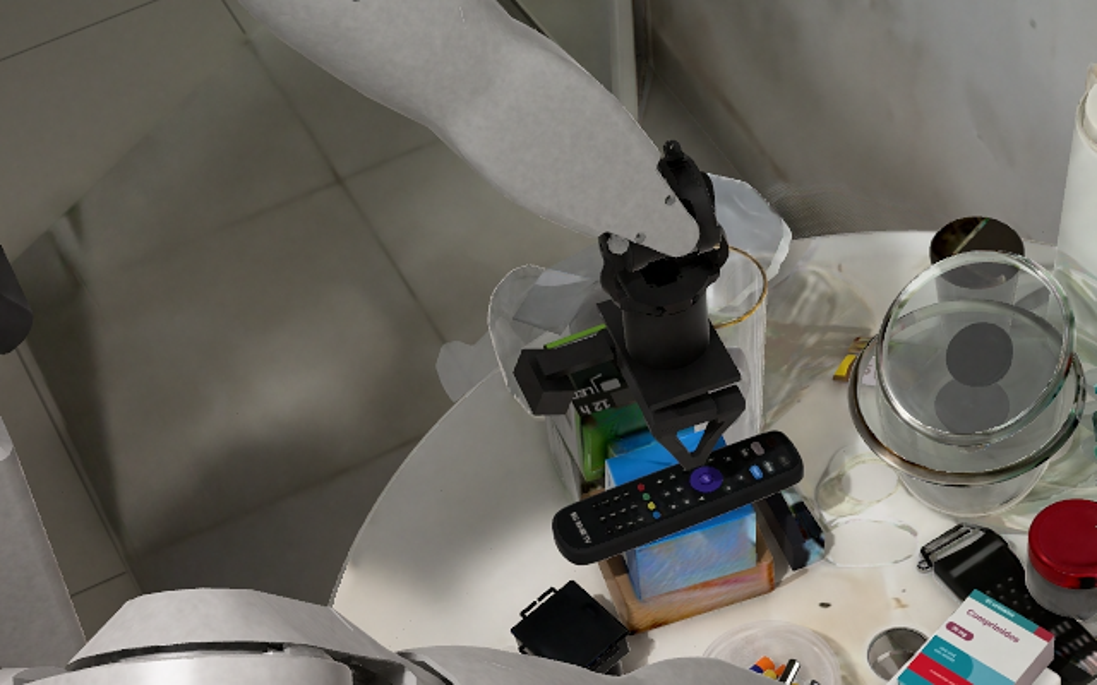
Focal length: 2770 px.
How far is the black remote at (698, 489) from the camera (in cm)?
202.1
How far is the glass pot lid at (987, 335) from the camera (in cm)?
202.8
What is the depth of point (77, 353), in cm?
331.8
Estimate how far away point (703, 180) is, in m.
1.759
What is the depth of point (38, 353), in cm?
332.5
